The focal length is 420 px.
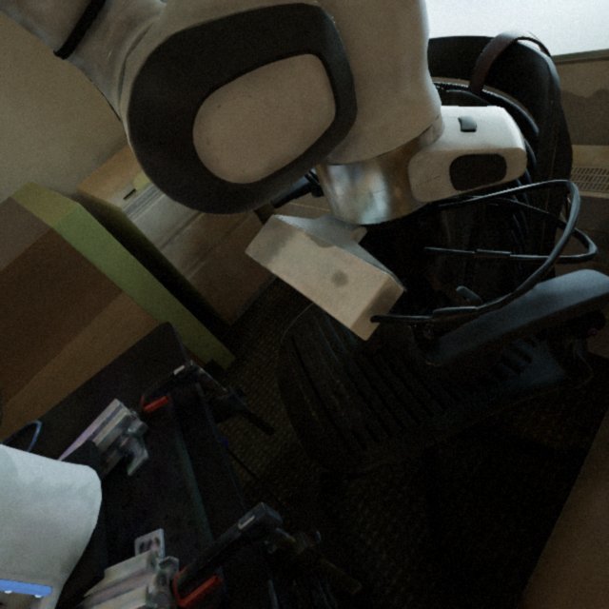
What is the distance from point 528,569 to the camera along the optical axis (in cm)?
83.3

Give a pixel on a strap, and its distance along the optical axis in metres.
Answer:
(491, 49), 0.511 metres

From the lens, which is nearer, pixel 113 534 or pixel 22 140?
pixel 113 534

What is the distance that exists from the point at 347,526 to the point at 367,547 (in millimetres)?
70

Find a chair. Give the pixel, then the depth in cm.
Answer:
[564,355], 54.7 cm

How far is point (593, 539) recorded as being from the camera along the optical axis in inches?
20.73

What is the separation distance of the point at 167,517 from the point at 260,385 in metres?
1.056

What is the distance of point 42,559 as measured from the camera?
38.0 cm

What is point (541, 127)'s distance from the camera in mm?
426

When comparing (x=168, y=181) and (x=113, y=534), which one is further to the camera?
(x=113, y=534)

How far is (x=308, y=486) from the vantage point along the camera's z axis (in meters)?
1.123

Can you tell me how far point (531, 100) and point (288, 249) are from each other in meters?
0.357

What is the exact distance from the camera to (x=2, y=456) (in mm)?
387

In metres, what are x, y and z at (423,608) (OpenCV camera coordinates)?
(0.247, 0.630, 0.869)

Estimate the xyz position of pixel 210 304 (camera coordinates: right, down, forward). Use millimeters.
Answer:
(-376, -2, 1684)

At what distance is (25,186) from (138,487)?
1.610 m

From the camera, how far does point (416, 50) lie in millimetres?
216

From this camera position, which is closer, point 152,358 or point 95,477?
point 95,477

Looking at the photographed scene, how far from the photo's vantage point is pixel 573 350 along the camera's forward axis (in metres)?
0.546
